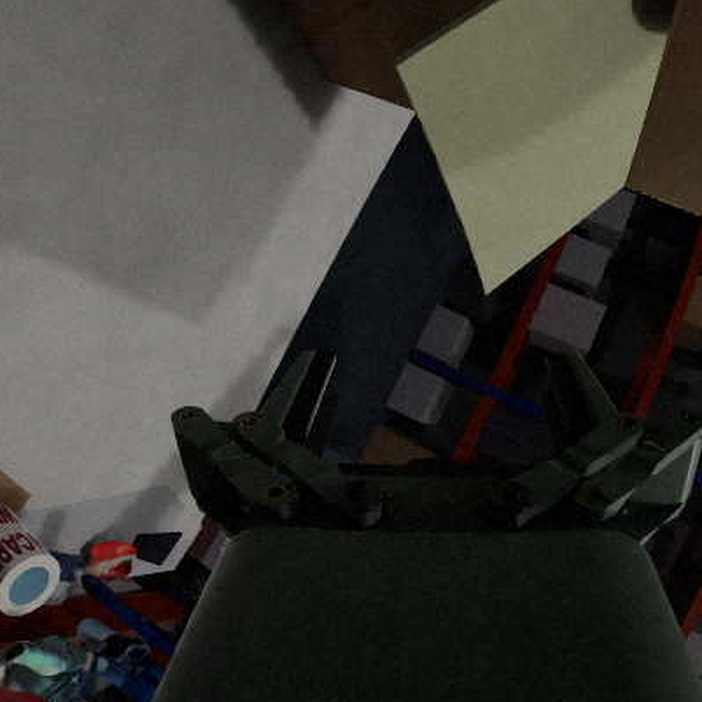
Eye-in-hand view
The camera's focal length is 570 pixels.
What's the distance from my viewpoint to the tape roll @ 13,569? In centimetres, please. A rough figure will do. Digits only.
55
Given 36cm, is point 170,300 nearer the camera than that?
No
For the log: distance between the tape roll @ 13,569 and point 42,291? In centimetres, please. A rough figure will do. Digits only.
31
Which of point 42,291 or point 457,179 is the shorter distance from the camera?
point 457,179
